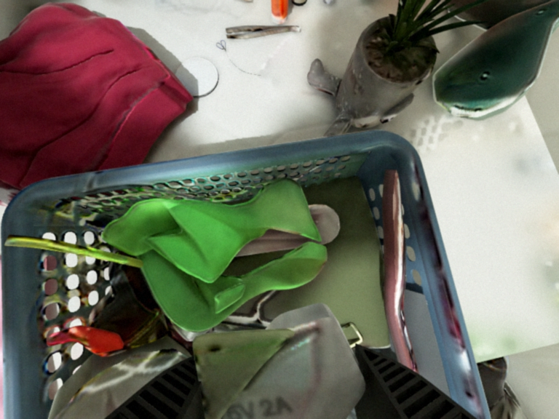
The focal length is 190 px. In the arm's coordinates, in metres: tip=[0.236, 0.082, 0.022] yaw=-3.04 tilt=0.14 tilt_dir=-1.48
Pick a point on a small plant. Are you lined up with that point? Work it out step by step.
Small plant: at (377, 88)
Spot straight below the gripper: (282, 293)
Offset right in the image ≈ 0.078 m
Offset up in the image ≈ 0.174 m
Image right, in the arm's axes = (cos(yaw), sin(yaw)) = (cos(-3.04), sin(-3.04)) = (-0.995, -0.101)
Image up, in the arm's axes = (-sin(yaw), cos(yaw)) = (0.101, -0.995)
Move = offset right × image right + offset up × image up = 0.078 × (-0.995, -0.101) + 0.174 × (0.101, -0.995) = (-0.060, -0.181) m
Goal = tip + move = (0.236, 0.082) + (-0.060, -0.181) = (0.176, -0.099) m
Length of the move = √((-0.060)² + (-0.181)²) = 0.191 m
Lined up (within 0.02 m)? 0.191 ≥ 0.02, so no
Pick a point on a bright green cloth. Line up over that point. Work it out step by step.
Bright green cloth: at (195, 303)
Spot straight below the gripper: (282, 293)
Offset right in the image ≈ -0.058 m
Offset up in the image ≈ 0.008 m (as if seen from straight overhead; perspective puts the point's pixel below the landing spot)
Image right, in the arm's axes = (cos(yaw), sin(yaw)) = (cos(-3.04), sin(-3.04)) = (-0.995, -0.101)
Image up, in the arm's axes = (-sin(yaw), cos(yaw)) = (0.101, -0.995)
Move = offset right × image right + offset up × image up = -0.058 × (-0.995, -0.101) + 0.008 × (0.101, -0.995) = (0.059, -0.002) m
Goal = tip + move = (0.236, 0.082) + (0.059, -0.002) = (0.295, 0.080) m
Length of the move = √(0.059² + (-0.002)²) = 0.059 m
Already lined up (within 0.02 m)? 0.059 ≥ 0.02, so no
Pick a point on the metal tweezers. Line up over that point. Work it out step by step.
Metal tweezers: at (289, 28)
Spot straight below the gripper: (282, 293)
Offset right in the image ≈ 0.009 m
Offset up in the image ≈ 0.296 m
Image right, in the arm's axes = (cos(yaw), sin(yaw)) = (cos(-3.04), sin(-3.04)) = (-0.995, -0.101)
Image up, in the arm's axes = (-sin(yaw), cos(yaw)) = (0.101, -0.995)
Move = offset right × image right + offset up × image up = 0.009 × (-0.995, -0.101) + 0.296 × (0.101, -0.995) = (0.021, -0.295) m
Goal = tip + move = (0.236, 0.082) + (0.021, -0.295) = (0.257, -0.213) m
Length of the move = √(0.021² + (-0.295)²) = 0.296 m
Already lined up (within 0.02 m)? 0.296 ≥ 0.02, so no
